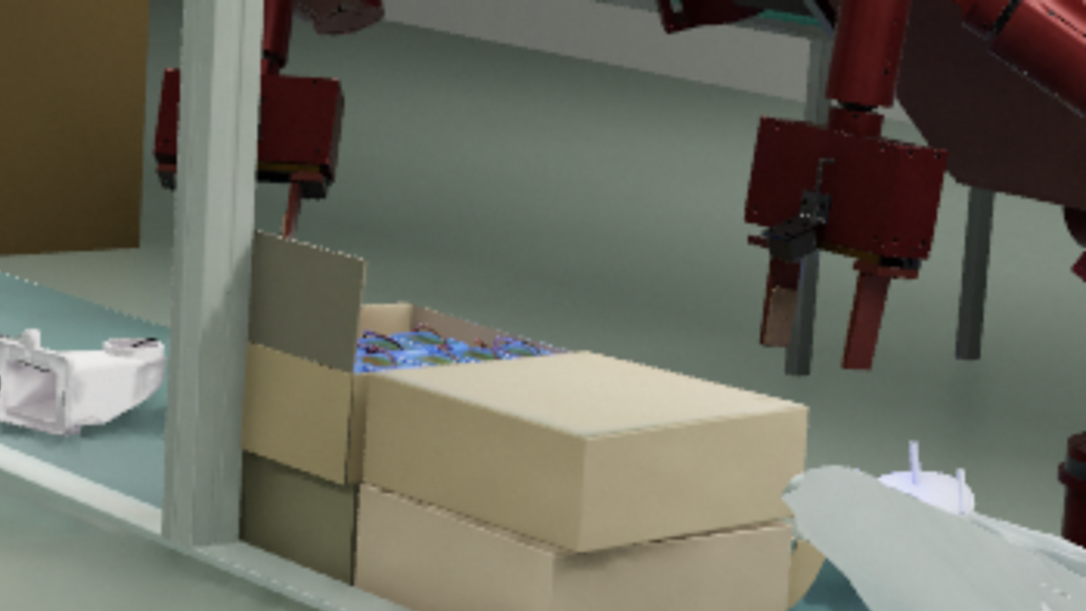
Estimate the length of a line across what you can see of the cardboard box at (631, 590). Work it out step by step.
Actual size ≈ 29.1 cm
Endpoints: (357, 565), (794, 605)
Apparent size = sqrt((794 - 357)^2 + (605 - 565)^2) = 439 px
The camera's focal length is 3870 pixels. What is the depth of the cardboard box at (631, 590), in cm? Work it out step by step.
Distance from the camera = focal length * actual size / apparent size = 3870 * 29.1 / 439 = 256.5 cm
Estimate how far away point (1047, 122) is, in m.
3.141
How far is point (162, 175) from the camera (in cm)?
308.2
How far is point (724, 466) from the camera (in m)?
2.489
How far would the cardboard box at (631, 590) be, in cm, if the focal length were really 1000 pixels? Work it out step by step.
Distance from the camera = focal length * actual size / apparent size = 1000 * 29.1 / 439 = 66.3 cm
